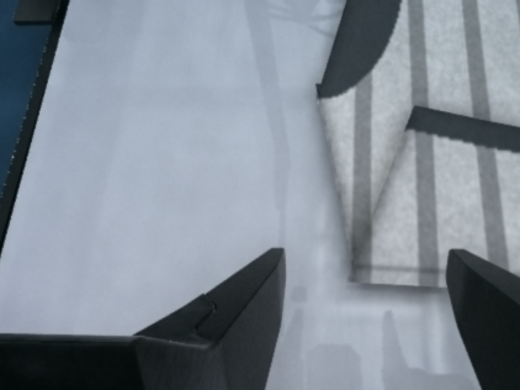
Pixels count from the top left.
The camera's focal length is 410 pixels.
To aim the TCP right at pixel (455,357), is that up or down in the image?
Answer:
Down
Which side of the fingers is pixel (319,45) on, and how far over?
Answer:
Left: 1.7 centimeters
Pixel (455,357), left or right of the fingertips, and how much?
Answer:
Right: 3.9 centimeters
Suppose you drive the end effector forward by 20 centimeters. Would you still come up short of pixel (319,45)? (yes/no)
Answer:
No
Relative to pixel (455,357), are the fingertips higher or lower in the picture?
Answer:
Higher
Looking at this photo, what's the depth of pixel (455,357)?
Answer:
15.8 centimeters
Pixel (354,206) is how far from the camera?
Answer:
17.4 centimeters
